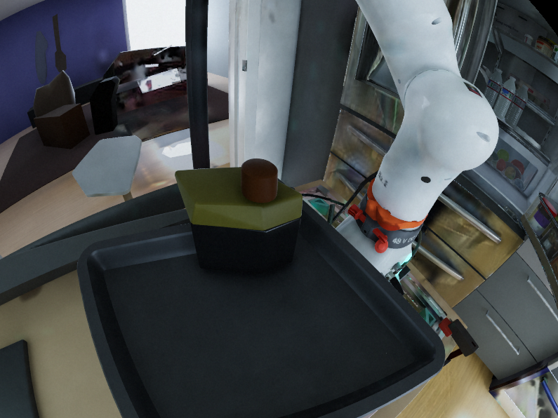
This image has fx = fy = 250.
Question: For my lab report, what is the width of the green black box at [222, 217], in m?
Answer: 0.124 metres.

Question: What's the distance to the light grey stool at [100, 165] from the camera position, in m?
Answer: 0.929 metres.

